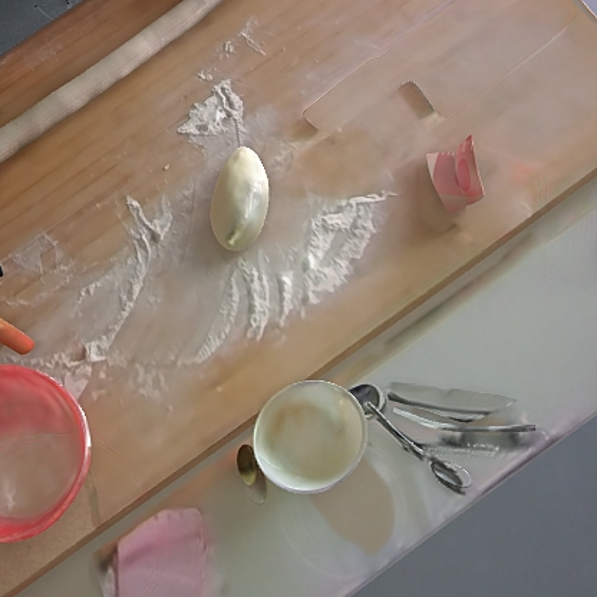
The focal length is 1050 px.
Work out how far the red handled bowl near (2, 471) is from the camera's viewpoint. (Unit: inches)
41.0 inches.
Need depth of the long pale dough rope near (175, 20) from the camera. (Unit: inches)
44.9 inches.
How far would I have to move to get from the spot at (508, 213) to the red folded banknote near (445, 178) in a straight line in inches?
2.9 inches.
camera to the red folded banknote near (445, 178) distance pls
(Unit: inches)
42.4 inches.
